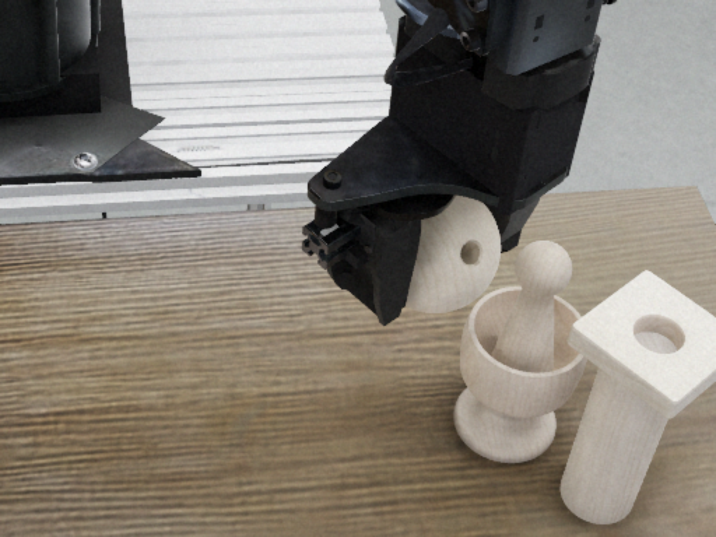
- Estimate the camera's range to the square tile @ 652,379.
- 464 millimetres.
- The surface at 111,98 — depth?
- 693 millimetres.
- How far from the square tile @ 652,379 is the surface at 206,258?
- 231 millimetres.
